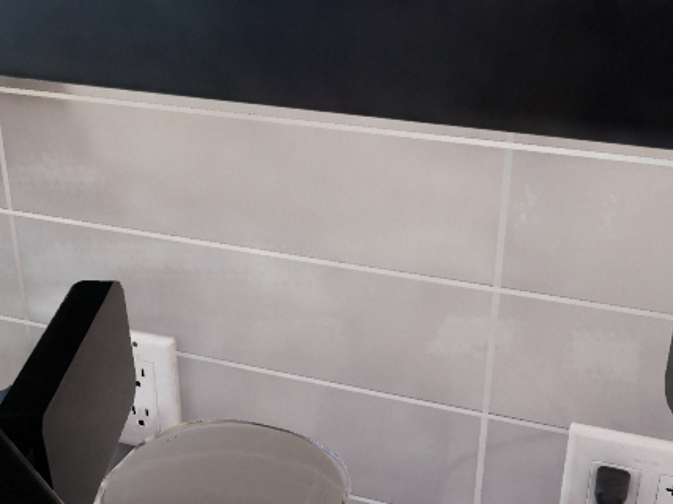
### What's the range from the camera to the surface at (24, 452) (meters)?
0.100

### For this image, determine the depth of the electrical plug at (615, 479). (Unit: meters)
0.593

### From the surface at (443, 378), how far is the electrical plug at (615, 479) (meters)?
0.137

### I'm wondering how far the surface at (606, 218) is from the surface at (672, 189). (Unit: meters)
0.044

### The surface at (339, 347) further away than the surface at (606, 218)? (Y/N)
Y

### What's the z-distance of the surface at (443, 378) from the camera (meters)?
0.637

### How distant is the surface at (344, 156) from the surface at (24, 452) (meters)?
0.509

